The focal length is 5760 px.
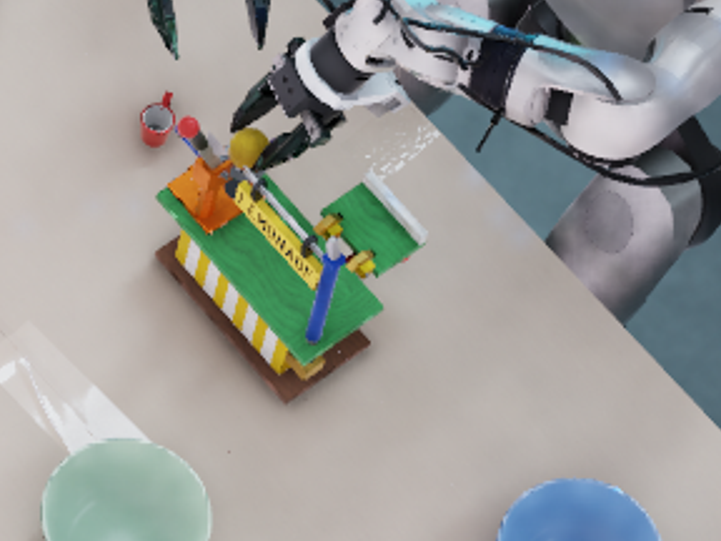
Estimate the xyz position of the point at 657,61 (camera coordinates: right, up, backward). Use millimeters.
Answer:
(222, 156, -4312)

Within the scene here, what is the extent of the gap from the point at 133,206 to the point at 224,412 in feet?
0.629

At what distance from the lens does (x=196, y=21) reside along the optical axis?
467.8 cm

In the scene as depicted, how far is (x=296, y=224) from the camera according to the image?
4376 mm

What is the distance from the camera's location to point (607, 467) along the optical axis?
4.547 meters

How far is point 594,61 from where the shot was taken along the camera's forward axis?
427.9cm

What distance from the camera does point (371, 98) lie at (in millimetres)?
4404

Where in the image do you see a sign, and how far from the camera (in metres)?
(284, 244), 4.405 metres

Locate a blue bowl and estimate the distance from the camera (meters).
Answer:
[599, 539], 4.504 meters

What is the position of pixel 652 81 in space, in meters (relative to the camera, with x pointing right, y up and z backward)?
(0.216, 0.140, -4.282)

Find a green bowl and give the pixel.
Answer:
(121, 539)

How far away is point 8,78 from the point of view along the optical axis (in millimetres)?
4630

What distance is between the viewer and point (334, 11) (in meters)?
4.382

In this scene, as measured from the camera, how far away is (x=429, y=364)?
4.566m
